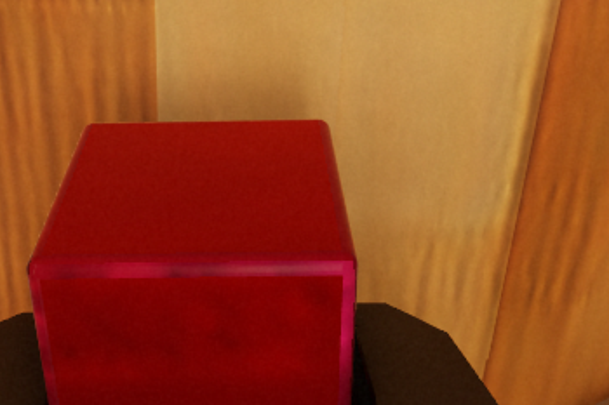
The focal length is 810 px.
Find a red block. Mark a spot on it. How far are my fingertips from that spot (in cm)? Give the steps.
Where the fingertips would meet: at (211, 375), depth ≈ 10.2 cm
Red block: at (166, 254), depth ≈ 7.2 cm
Ahead = object depth - fingertip depth = 7.2 - 10.2 = -3.0 cm
Right of the fingertips ≈ -0.3 cm
Down from the fingertips ≈ -2.0 cm
Total distance = sqrt(ahead^2 + right^2 + down^2) = sqrt((-3.0)^2 + (-0.3)^2 + (-2.0)^2) = 3.6 cm
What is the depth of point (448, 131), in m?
0.131
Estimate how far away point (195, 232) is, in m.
0.075
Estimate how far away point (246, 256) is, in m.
0.072
